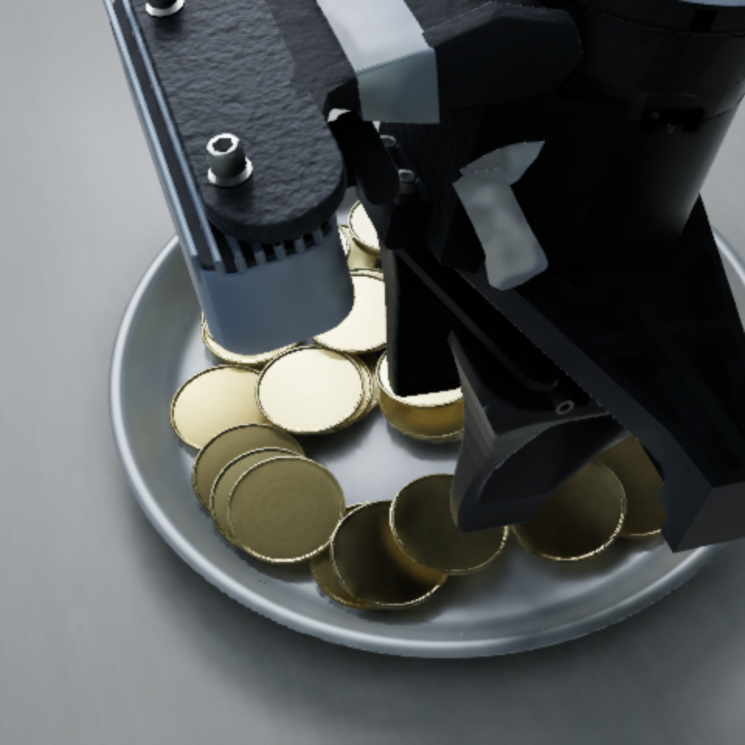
the gold coin at [300, 500] width estimate	3.4 centimetres.
depth reading for the gold coin at [300, 500]	33.0 centimetres.
